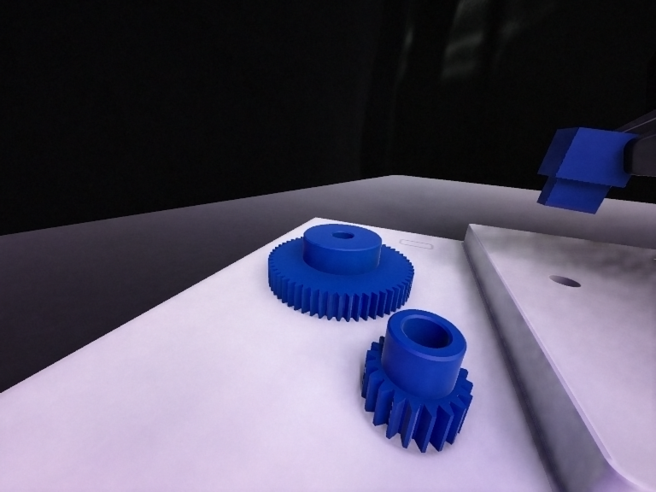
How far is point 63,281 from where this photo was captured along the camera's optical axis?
10.8 centimetres

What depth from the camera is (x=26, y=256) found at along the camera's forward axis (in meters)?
0.127

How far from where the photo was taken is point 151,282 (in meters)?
0.112

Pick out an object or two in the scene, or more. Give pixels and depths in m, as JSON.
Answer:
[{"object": "large blue disc", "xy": [334, 261], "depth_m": 0.093}]

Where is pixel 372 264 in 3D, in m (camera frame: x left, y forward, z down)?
(-0.018, 0.099, 0.007)

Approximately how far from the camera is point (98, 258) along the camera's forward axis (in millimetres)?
130

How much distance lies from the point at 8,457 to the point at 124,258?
0.346ft

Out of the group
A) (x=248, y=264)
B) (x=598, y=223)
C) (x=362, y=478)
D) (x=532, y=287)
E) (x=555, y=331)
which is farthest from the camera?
(x=598, y=223)

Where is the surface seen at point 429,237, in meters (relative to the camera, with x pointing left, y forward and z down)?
(-0.071, 0.176, -0.006)

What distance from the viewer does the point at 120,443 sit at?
0.047m

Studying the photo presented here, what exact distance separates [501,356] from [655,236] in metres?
0.324

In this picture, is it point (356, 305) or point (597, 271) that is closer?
point (356, 305)

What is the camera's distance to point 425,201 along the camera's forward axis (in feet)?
1.147

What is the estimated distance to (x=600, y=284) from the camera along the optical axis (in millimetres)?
93

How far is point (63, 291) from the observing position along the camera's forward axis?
10.1 centimetres

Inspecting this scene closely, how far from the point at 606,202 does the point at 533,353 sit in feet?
2.029

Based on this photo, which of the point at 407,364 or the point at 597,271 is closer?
the point at 407,364

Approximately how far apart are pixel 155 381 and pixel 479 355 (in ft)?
0.287
